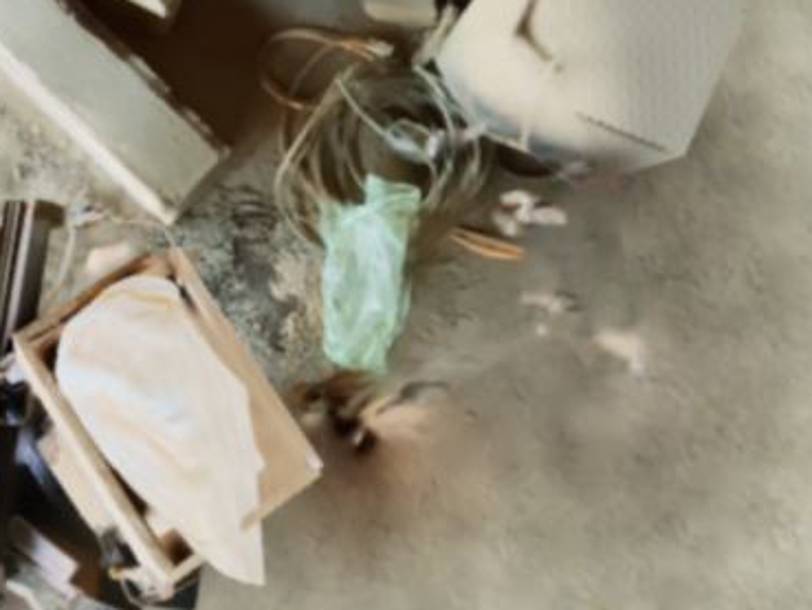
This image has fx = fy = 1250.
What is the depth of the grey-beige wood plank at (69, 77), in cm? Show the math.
Actual size: about 15.8 cm
Edges: (48, 99), (105, 43)
Size in the image = sqrt((105 - 48)^2 + (99 - 43)^2) = 80 px
Depth = focal length * actual size / size in the image = 1250 * 15.8 / 80 = 246.9 cm
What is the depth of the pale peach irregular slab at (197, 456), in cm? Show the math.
Actual size: about 28.8 cm
Edges: (94, 299), (264, 557)
Size in the image = sqrt((264 - 94)^2 + (557 - 299)^2) = 309 px
Depth = focal length * actual size / size in the image = 1250 * 28.8 / 309 = 116.5 cm
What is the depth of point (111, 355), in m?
1.11
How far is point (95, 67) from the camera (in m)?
2.42
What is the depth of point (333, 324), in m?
2.50
